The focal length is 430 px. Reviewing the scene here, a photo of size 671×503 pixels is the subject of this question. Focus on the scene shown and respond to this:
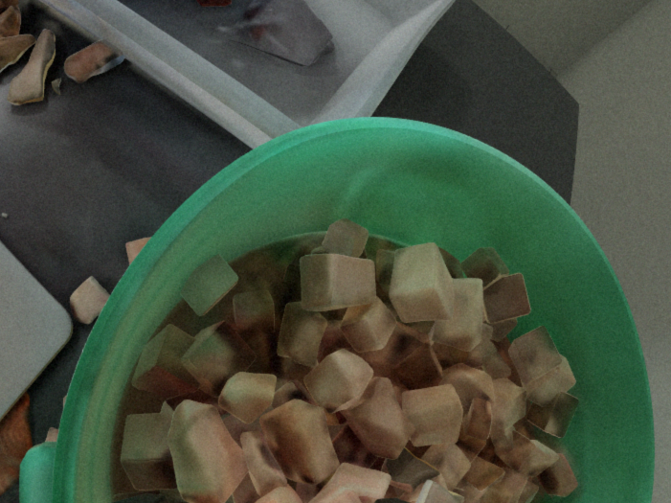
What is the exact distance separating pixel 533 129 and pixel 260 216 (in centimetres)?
44.1

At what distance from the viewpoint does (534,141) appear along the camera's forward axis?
1.572 ft

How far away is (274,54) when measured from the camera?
1.095 ft

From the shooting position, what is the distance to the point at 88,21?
25.0 centimetres

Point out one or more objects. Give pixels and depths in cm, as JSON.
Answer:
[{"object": "long pale meat scrap", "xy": [41, 57], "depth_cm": 24.0}, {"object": "pale chunk", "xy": [92, 307], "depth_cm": 21.0}]

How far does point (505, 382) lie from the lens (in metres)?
0.220

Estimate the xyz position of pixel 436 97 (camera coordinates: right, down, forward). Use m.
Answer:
(0.105, -0.158, 0.418)

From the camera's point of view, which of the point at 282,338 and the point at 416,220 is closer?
the point at 282,338

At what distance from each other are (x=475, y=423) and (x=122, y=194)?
24.2cm

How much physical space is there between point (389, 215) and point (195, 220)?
0.129m

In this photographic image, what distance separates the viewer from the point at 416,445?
18.0cm

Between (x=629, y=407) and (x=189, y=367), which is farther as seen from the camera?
(x=629, y=407)

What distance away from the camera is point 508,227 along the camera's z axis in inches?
8.80

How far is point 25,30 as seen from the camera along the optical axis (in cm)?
25.1

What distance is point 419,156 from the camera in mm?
185

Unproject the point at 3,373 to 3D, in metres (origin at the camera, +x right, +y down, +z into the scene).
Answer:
(-0.179, 0.066, 0.179)

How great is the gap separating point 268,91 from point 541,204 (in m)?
0.221

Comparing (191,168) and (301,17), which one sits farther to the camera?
(301,17)
